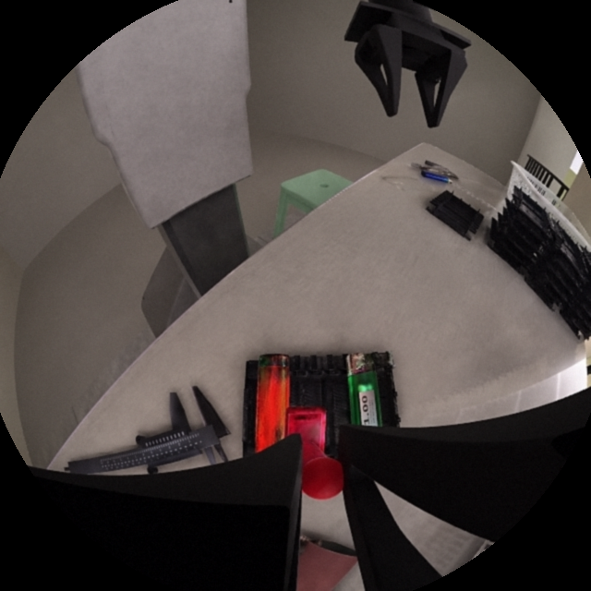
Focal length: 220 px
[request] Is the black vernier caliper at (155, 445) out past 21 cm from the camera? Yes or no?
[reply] no
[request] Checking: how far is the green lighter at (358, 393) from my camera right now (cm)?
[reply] around 13.0 cm
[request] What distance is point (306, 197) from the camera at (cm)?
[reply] around 77.8 cm
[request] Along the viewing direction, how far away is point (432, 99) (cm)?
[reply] around 11.5 cm
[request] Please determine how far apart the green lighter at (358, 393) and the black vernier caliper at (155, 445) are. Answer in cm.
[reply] around 16.4 cm
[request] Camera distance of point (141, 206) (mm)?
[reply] around 183 mm
